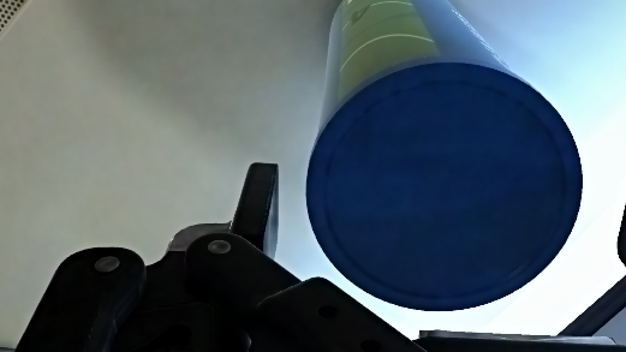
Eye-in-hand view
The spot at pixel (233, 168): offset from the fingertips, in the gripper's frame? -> Move 9 centimetres left, 9 centimetres down and 21 centimetres forward.
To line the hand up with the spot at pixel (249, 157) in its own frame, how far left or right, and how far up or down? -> It's 8 centimetres left and 9 centimetres down.
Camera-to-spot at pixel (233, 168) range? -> Roughly 40 centimetres.
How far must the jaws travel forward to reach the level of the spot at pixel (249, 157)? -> Around 21 centimetres to go.
